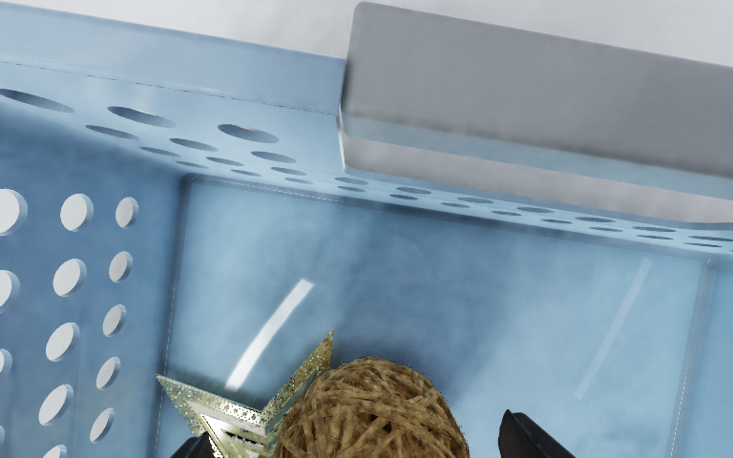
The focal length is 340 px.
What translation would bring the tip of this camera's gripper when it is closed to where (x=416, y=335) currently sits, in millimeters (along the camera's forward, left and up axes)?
(31, -19, 19)

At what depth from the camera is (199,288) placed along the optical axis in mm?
117

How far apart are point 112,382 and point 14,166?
2.57 inches

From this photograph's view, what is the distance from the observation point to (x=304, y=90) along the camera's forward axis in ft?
0.11

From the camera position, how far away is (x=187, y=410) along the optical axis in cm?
11.3

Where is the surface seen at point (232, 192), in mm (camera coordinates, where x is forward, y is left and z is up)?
(116, 45, 12)

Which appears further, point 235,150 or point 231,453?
point 231,453

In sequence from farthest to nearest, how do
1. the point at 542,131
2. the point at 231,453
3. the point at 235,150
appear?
the point at 231,453 > the point at 235,150 > the point at 542,131

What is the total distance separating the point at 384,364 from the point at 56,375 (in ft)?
0.26

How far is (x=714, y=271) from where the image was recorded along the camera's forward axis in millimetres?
122

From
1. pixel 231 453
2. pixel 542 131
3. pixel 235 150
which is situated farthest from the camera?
pixel 231 453

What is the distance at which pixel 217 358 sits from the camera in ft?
0.39

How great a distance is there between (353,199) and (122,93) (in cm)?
8.3

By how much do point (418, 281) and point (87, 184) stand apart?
96mm

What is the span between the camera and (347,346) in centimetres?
12.0

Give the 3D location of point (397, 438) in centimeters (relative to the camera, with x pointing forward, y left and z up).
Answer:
(7.8, -0.7, -4.8)

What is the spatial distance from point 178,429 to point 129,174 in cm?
9.0

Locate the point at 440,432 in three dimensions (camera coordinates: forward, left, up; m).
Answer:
(0.084, -0.018, -0.050)

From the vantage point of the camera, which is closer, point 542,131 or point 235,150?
point 542,131

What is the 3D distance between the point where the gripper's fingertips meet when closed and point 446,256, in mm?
63

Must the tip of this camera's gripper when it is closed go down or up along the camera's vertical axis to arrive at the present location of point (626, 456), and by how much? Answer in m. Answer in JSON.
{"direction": "down", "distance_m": 0.028}

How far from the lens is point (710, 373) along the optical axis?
0.389 feet

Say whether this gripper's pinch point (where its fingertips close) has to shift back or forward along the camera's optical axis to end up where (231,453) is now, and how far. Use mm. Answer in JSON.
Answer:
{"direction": "forward", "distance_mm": 24}

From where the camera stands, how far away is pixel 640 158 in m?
0.04

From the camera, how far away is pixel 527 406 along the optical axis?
12.4cm

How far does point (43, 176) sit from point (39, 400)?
1.92 inches
